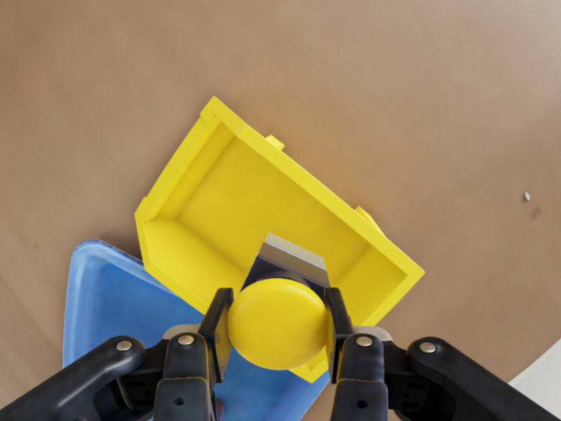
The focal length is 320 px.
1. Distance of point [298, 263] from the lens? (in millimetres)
The depth is 151 millimetres.
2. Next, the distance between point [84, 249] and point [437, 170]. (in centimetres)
Just about 31.2 centimetres.
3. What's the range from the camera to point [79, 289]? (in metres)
Estimated at 0.258 metres.
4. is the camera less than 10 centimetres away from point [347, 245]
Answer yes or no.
no
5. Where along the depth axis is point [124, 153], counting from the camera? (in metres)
Maybe 0.252 metres.
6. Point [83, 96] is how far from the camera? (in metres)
It's about 0.242 metres away.
